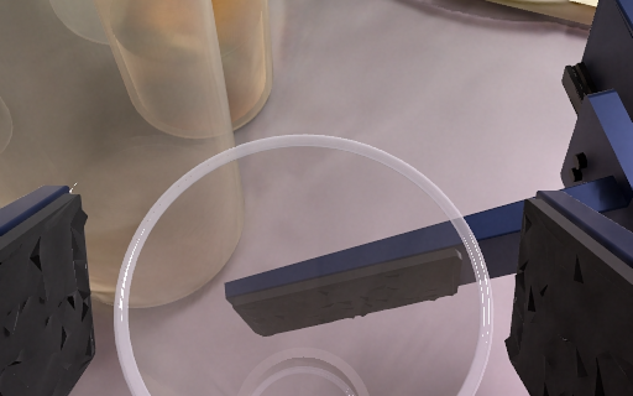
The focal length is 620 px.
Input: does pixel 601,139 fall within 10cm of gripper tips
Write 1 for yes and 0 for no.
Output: 1
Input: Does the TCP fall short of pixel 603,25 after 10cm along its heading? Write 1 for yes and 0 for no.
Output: 0
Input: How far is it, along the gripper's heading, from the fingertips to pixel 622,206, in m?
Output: 0.039m
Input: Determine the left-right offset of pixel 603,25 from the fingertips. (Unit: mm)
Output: right 73mm
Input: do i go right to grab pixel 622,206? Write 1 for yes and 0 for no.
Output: 1
